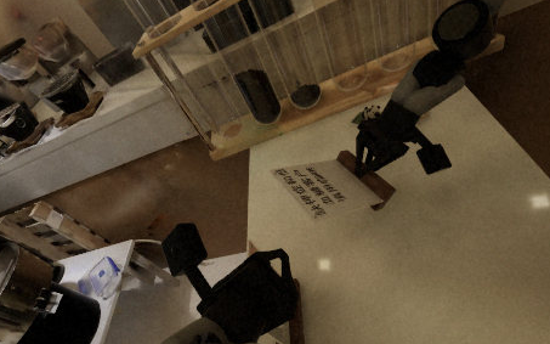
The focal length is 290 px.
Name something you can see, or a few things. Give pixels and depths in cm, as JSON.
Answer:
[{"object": "clear food box", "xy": [101, 276], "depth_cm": 134.7}, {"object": "white paper sign", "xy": [333, 192], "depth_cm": 51.7}]

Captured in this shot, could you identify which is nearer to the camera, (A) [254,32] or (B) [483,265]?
(B) [483,265]

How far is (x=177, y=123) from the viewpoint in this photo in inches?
44.64

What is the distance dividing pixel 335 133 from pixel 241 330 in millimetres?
700

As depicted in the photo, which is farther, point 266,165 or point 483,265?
point 266,165

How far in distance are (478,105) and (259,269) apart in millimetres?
718

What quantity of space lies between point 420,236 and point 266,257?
393mm

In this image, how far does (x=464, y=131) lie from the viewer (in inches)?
27.84

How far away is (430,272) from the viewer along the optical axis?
52.5 cm

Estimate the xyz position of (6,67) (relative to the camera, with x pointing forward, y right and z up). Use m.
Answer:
(1.209, -1.196, 0.451)

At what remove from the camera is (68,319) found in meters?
1.123

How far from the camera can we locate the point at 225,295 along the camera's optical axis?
265 mm

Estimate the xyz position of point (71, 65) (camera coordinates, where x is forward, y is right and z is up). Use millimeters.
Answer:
(1500, -1105, 556)

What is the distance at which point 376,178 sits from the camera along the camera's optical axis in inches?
22.11

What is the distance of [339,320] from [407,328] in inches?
4.30

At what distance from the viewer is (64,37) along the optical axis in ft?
4.819

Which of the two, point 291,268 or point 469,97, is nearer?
point 291,268

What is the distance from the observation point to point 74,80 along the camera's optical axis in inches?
42.49
